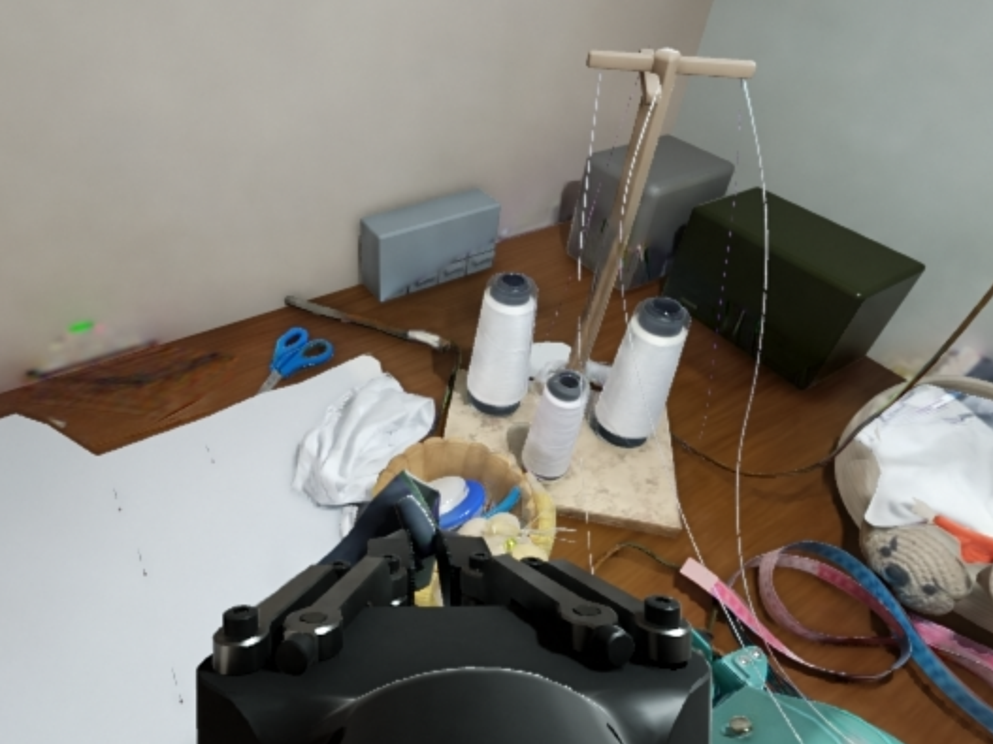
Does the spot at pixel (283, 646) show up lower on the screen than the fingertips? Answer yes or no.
yes
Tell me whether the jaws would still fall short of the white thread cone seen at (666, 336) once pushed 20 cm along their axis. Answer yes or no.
yes
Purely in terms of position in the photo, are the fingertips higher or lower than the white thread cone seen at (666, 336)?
lower
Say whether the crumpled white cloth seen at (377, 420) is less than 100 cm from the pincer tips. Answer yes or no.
yes
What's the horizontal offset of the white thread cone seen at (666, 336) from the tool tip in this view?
right: 25.1 cm
